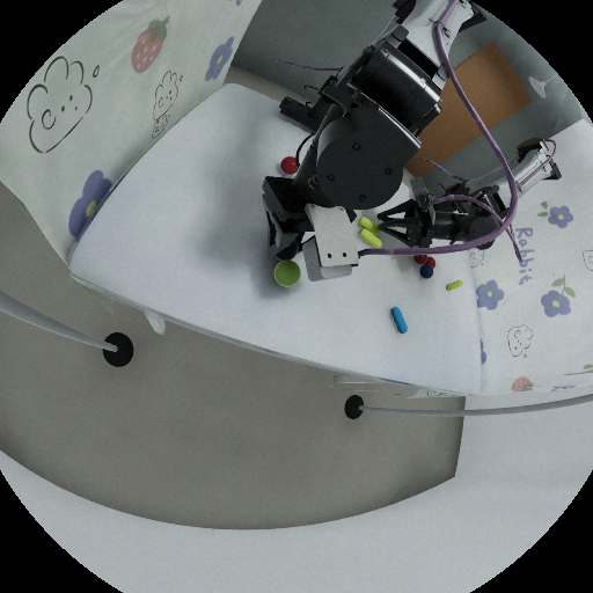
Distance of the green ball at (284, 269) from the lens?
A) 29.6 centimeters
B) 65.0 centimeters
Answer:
A
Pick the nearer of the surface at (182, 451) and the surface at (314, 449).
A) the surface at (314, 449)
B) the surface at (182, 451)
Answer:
B
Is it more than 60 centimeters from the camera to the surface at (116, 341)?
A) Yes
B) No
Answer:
A
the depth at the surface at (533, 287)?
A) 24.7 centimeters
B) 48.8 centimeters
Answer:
B
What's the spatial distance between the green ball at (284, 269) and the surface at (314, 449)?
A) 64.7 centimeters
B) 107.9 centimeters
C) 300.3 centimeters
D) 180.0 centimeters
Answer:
B
